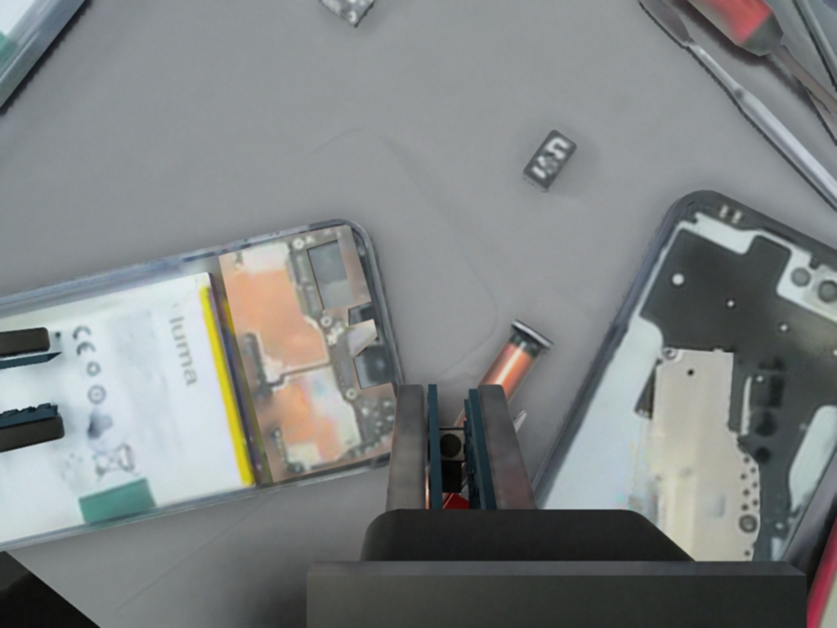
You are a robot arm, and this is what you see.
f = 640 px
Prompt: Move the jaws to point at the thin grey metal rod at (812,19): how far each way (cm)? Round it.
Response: Right: 11 cm; up: 9 cm

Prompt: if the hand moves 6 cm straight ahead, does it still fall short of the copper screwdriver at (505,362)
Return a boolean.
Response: False

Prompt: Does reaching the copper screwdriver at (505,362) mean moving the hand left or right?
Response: Right

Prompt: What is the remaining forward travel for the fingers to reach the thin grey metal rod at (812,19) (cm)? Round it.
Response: Approximately 7 cm

